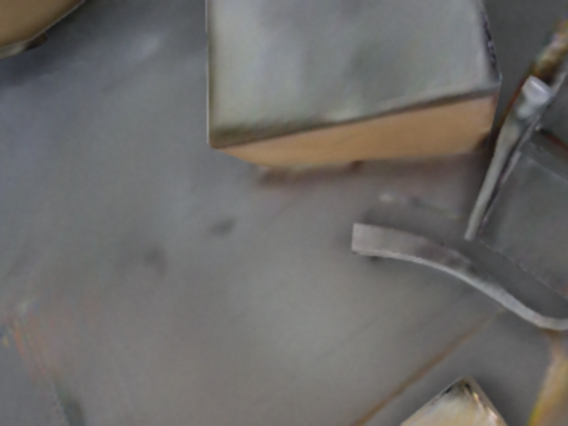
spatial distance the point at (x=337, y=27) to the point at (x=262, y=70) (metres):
0.02
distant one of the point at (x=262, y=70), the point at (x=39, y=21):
point at (x=39, y=21)
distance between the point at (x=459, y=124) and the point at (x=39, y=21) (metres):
0.14
